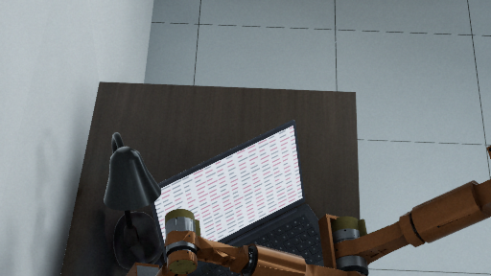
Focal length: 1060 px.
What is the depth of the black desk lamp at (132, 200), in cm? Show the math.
Physical size ≈ 8.5 cm
Opposite edges: (103, 201), (155, 200)
Apparent size = sqrt((155 - 103)^2 + (201 - 200)^2) = 52 px
Distance from the camera = focal length * physical size / apparent size = 1060 * 8.5 / 52 = 173.3 cm
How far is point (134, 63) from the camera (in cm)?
304.3
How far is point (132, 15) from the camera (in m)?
2.947
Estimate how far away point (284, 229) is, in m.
2.098
